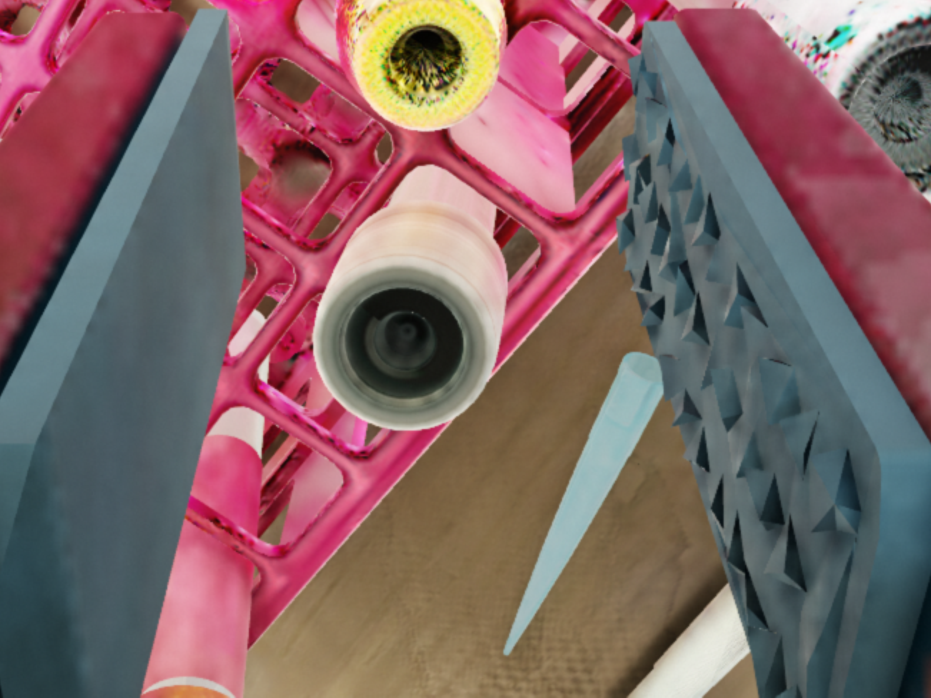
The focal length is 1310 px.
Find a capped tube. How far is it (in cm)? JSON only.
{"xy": [371, 342], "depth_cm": 10.9}
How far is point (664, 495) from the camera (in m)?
0.239
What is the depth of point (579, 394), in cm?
23.2
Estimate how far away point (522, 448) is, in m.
0.239
